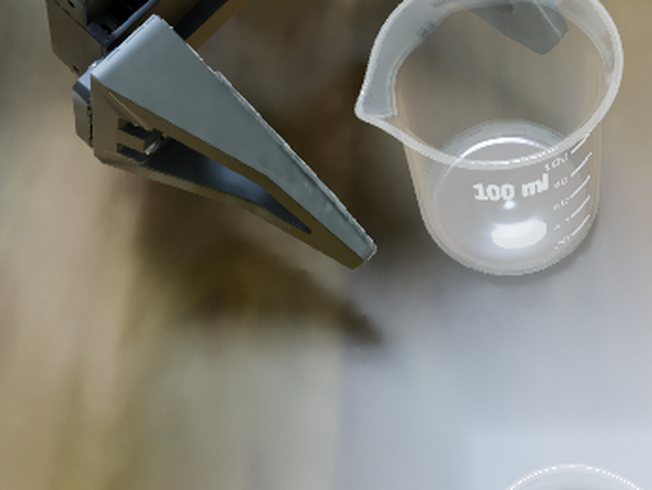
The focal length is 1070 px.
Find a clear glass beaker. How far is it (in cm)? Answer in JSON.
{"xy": [521, 181], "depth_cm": 25.3}
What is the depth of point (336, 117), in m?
0.340
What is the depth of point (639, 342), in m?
0.284
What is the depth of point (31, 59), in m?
0.377
